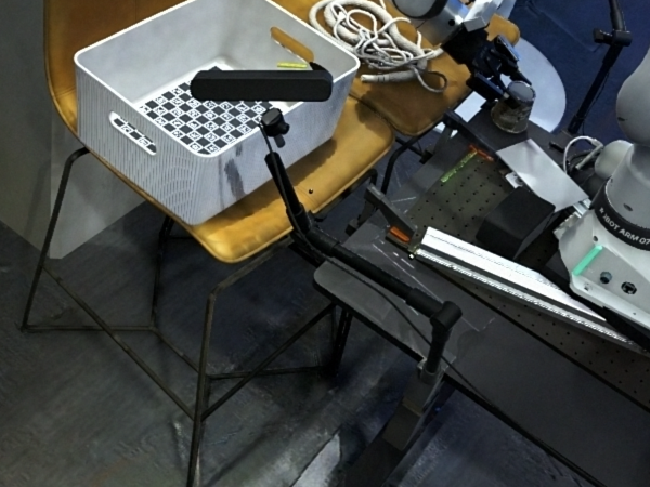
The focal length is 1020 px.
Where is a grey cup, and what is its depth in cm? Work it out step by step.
Position in the image: (519, 118)
Edge pixels: (502, 128), (530, 86)
Size in the image = sqrt((530 - 502)**2 + (128 - 86)**2) = 50 px
Physical size ~ 8.9 cm
Depth = focal length * physical size / size in the image = 1020 * 8.9 / 50 = 181.6 cm
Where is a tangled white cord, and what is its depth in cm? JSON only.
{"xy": [366, 33], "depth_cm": 195.7}
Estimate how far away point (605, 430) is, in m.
1.468
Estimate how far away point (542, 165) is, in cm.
173.2
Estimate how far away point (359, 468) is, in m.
2.083
